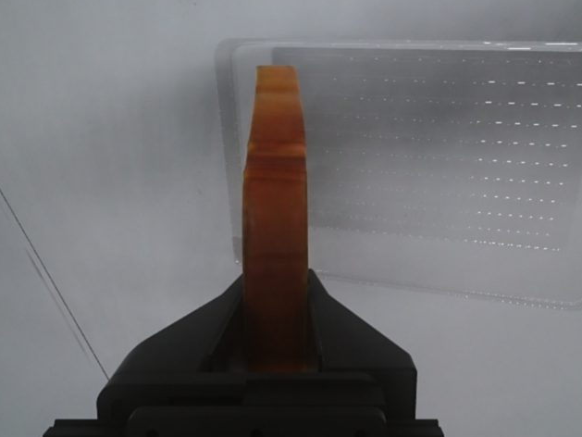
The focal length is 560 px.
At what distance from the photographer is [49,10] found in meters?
0.36

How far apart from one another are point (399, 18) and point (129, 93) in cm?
18.1

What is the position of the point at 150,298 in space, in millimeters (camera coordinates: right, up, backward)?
(-111, -63, -445)

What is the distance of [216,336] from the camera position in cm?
14.3

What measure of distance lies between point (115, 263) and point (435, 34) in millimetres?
291

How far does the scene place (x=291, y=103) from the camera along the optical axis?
0.22m

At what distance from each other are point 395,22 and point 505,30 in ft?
0.19

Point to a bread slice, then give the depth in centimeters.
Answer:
(266, 158), 18.1 centimeters

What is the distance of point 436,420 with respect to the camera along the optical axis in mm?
116

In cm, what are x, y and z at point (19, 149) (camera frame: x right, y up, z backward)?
(-20.0, 5.1, -41.7)

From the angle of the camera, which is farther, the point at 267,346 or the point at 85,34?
the point at 85,34

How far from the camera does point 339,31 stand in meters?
0.31

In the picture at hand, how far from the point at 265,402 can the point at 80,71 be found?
1.050 feet

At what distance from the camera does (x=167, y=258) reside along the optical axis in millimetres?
421

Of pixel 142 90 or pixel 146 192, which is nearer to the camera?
pixel 142 90

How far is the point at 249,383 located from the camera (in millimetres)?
120

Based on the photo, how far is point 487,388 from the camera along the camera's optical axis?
38.7 cm

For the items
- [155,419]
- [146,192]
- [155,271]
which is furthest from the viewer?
[155,271]
